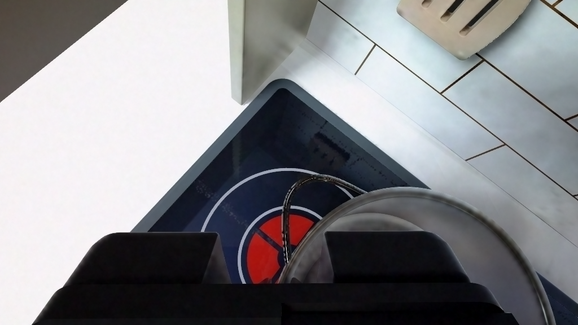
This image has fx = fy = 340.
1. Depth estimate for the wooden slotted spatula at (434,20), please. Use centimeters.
14.2 centimetres
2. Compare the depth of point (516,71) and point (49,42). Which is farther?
point (49,42)
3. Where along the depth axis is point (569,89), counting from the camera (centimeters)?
15.1 centimetres
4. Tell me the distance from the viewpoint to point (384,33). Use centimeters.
19.4 centimetres
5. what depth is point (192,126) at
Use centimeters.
21.2 centimetres
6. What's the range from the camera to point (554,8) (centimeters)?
13.1 centimetres
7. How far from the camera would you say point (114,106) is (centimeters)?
20.8 centimetres
